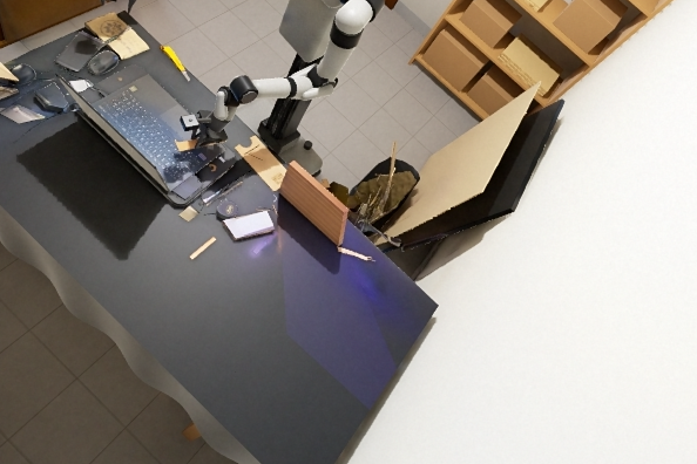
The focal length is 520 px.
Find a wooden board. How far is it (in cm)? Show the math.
Pixel: (309, 199)
Edges: (285, 174), (344, 229)
Span in the image = sqrt((344 - 285)^2 + (229 - 174)^2) = 81 px
True span ≈ 24.9 cm
Distance from the camera = focal length * true span / span in the image = 520 * 24.9 / 81 = 159.9 cm
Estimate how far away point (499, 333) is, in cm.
123.0
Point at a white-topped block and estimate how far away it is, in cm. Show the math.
Pixel: (256, 224)
Edges: (227, 230), (270, 221)
Span in the image = sqrt((270 - 227)^2 + (230 - 221)^2) = 44 px
True span ≈ 13.4 cm
Distance from the camera = focal length * true span / span in the image = 520 * 13.4 / 44 = 158.4 cm
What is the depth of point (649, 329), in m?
0.78
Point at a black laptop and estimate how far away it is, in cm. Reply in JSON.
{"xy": [151, 132], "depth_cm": 158.5}
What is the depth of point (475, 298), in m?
1.56
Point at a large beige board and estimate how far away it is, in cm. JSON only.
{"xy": [481, 143], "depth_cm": 235.0}
